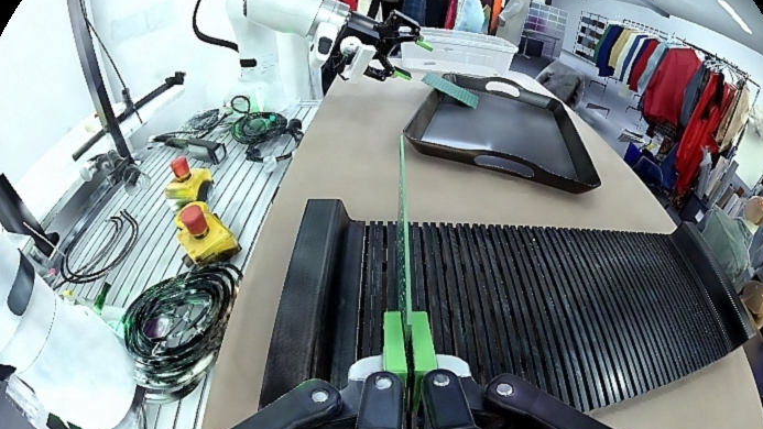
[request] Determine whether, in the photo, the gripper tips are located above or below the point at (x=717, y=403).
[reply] The gripper tips appear above the point at (x=717, y=403) in the photo.
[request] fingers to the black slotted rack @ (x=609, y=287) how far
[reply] Around 8.6 in, I'd say.
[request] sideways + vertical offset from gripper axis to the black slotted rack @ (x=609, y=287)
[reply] Shift 7.7 in right and 1.4 in down.
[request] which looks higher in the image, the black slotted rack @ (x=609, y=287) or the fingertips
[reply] In the image, the black slotted rack @ (x=609, y=287) appears higher than the fingertips.
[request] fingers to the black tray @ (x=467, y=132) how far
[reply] Around 16.2 in, I'd say.
